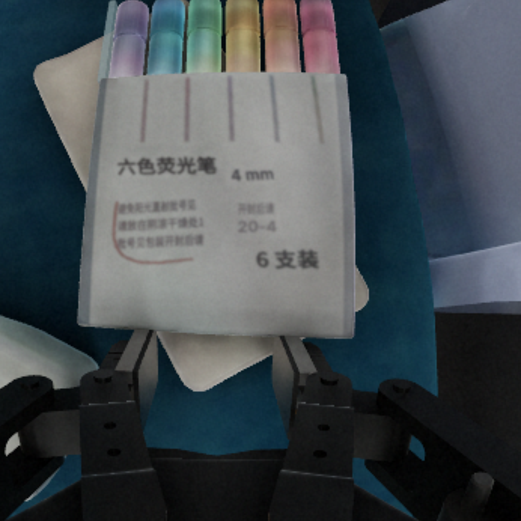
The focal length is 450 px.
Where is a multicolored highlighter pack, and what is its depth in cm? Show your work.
Position in the image: (172, 152)
Edges: (90, 157), (352, 167)
Size in pixels = sqrt((352 - 90)^2 + (167 - 157)^2) = 262 px
Real size ≈ 9.3 cm
Depth = focal length * real size / size in pixels = 450 * 9.3 / 262 = 16.0 cm
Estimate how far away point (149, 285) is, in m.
0.152
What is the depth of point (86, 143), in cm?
17.8
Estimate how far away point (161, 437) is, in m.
0.185
